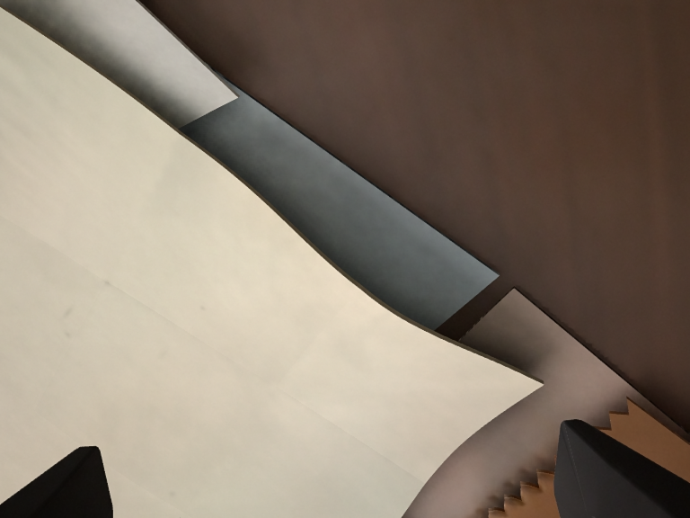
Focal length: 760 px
Q1. is pixel x=88, y=500 further away than 6.6 inches from cam
A1. No

Q2. Pixel x=440, y=300 is how far from the camera?
A2. 8.7 inches

Q3. Need depth of pixel x=431, y=504 from the camera.
A3. 10.2 inches

Q4. Camera-wise, pixel x=256, y=202 or pixel x=231, y=495, which is closer?
A4. Pixel x=256, y=202

Q5. Quick check: how far is pixel x=211, y=167 from pixel x=88, y=500?
A5. 4.4 inches

